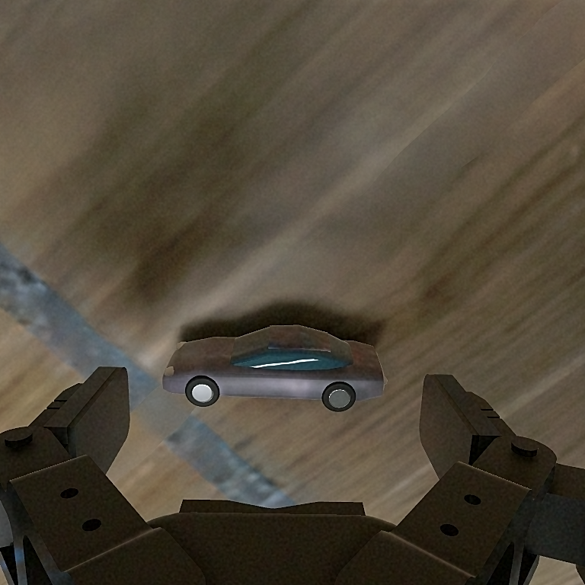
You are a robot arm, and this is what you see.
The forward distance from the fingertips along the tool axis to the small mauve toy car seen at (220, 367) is 0.3 inches.
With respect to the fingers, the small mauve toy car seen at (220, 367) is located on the left.
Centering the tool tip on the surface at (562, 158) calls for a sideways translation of 3.6 inches to the right.
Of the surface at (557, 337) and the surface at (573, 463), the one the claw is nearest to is the surface at (557, 337).
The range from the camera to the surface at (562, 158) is 6.4 inches.
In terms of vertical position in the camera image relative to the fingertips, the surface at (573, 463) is further down.
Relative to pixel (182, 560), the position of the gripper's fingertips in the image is higher.
